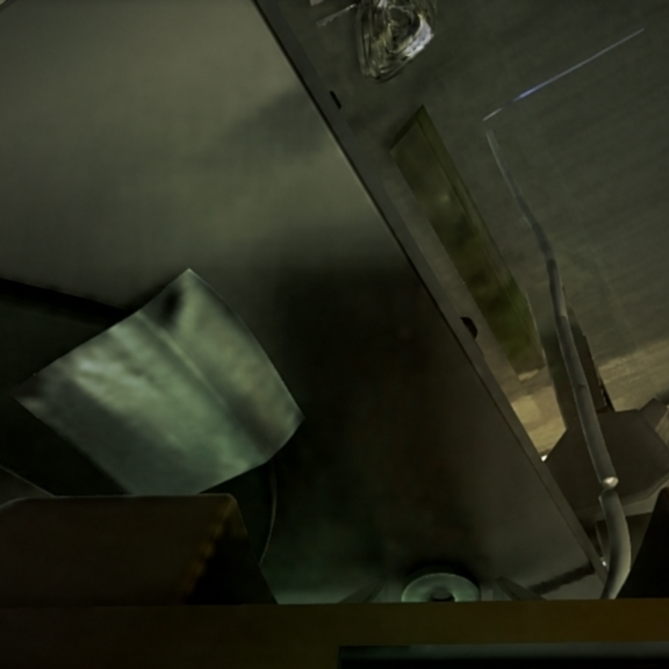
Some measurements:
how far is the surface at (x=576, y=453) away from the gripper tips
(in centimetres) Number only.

9.0

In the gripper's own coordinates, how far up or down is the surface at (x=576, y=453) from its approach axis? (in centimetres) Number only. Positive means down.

1.6

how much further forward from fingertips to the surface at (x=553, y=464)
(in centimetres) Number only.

7.3

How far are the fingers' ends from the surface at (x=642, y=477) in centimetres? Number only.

8.7

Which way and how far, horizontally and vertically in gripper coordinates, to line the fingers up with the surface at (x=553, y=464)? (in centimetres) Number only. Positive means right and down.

(4.3, 2.0)

